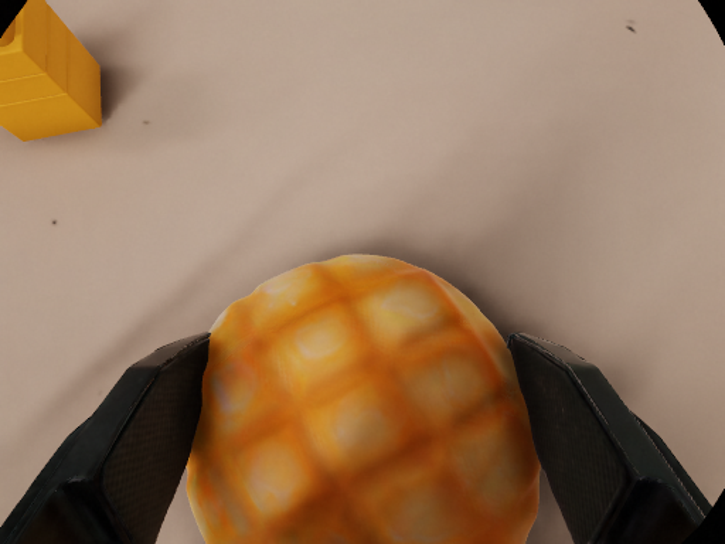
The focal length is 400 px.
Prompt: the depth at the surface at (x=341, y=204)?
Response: Around 15.0 centimeters.

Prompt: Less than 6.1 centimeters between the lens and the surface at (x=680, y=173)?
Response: no

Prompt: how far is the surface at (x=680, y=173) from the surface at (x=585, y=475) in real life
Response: The distance is about 13.2 centimeters.

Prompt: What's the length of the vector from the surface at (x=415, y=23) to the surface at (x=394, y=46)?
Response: Straight line: 1.5 centimeters.

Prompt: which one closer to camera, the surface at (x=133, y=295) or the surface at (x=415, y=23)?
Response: The surface at (x=133, y=295) is in front.

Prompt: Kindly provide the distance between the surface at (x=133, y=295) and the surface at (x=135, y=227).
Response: Approximately 2.6 centimeters.

